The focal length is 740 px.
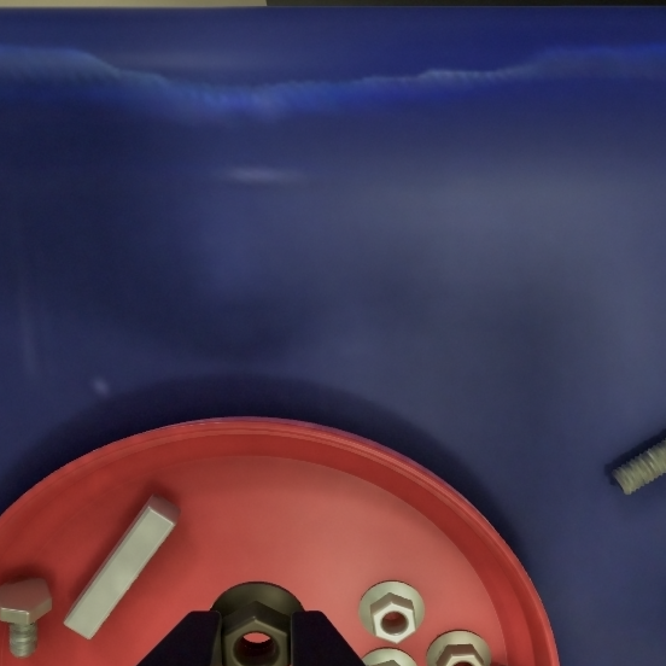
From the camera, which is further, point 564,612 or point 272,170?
point 564,612

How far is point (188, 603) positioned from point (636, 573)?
96 mm

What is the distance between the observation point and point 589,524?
0.157 metres

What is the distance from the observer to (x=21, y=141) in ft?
0.449

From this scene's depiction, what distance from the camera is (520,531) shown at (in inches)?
6.18

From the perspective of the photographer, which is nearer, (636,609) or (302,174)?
(302,174)

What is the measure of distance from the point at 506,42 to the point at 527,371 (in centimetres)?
6.2

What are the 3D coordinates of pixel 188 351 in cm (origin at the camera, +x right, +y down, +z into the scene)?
(-2.9, 0.4, 14.6)

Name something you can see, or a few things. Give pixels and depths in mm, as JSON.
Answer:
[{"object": "silver nut", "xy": [449, 649], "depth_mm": 155}, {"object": "silver bolt", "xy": [23, 600], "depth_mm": 145}]

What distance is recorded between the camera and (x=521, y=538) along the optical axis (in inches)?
6.19

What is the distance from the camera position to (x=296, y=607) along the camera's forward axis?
0.096 m

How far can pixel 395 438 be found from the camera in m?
0.152

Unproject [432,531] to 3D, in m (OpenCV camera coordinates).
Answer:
(0.021, 0.041, 0.153)

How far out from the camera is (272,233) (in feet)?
0.466

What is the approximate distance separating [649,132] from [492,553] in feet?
0.282

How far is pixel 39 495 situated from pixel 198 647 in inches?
2.75

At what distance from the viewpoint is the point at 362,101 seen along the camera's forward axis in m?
0.139
